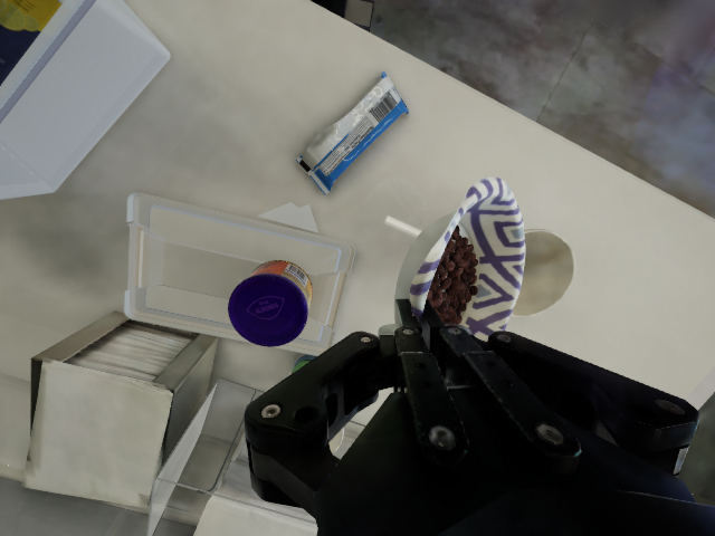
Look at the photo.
Kindly provide the distance between the patterned dish at x=478, y=222 and the snack bar at x=323, y=161. Answer: Just about 195 mm.
Say the depth of the metal napkin holder at x=190, y=382. Answer: The camera is 355 mm from the metal napkin holder at x=190, y=382.
How far from the camera would you say the clear plastic bin lid at x=167, y=296 is? Answer: Somewhere near 396 mm.
Is the snack bar at x=323, y=161 nearer than 200 mm to the camera or not? Answer: No.
